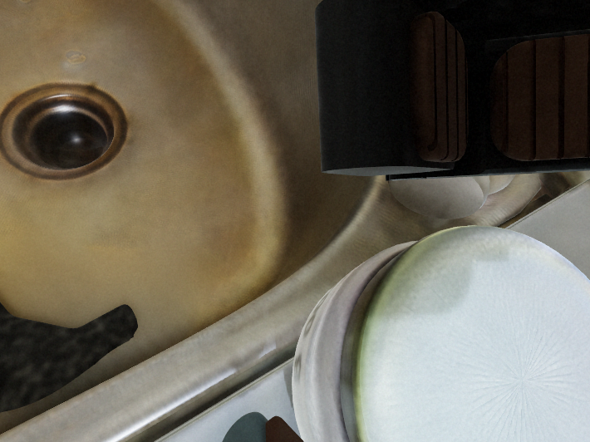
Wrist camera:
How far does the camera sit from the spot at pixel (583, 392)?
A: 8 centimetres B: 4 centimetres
A

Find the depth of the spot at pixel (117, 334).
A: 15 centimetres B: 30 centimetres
B

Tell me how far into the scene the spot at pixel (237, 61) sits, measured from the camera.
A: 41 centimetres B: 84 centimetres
A

